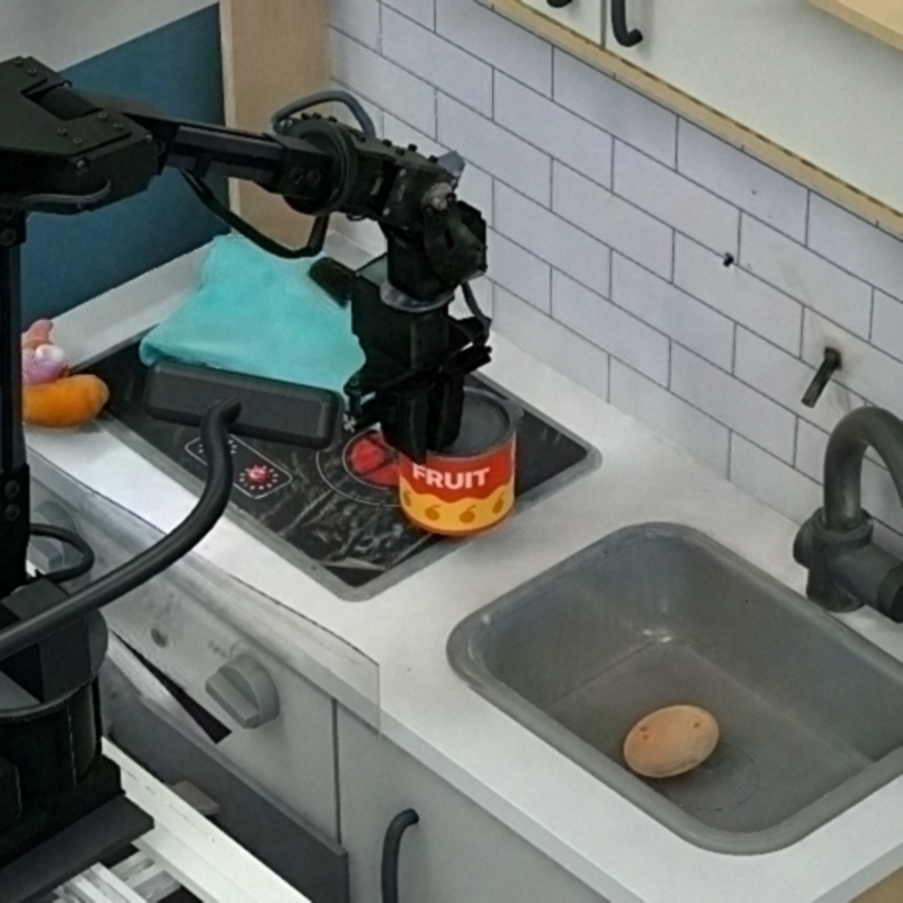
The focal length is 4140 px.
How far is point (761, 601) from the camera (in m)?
2.28
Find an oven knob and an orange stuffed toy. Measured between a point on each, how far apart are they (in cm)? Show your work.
Oven knob: pixel (259, 707), depth ~ 230.0 cm
Orange stuffed toy: pixel (49, 388), depth ~ 240.0 cm
Gap in the image plane ~ 21.7 cm
Depth gap = 240.0 - 230.0 = 10.0 cm
Distance = sqrt(gap in the image plane**2 + depth gap**2) = sqrt(21.7**2 + 10.0**2) = 23.9 cm
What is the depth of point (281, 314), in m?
2.46
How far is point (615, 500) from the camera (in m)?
2.35
